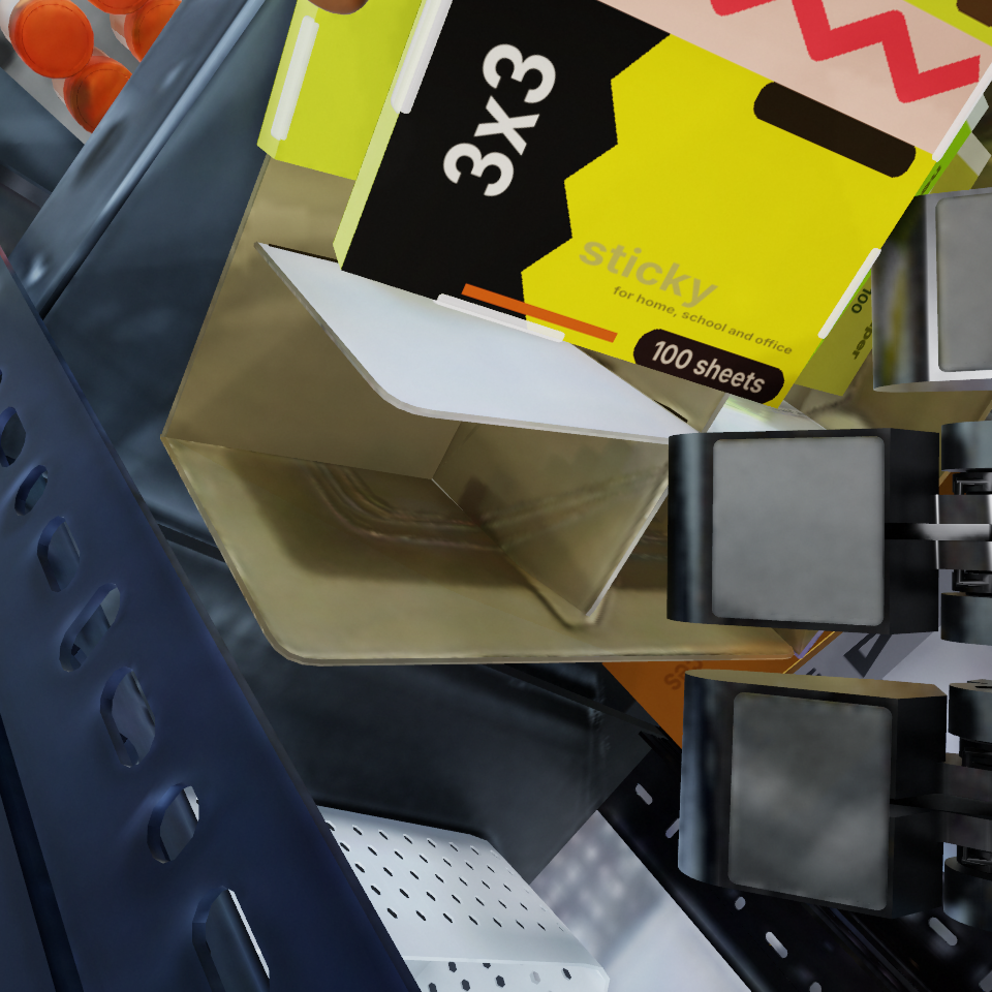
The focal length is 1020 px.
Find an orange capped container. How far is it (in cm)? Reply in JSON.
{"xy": [65, 43], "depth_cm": 43.3}
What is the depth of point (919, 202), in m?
0.156
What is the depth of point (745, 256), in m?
0.153
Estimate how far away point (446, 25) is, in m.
0.127
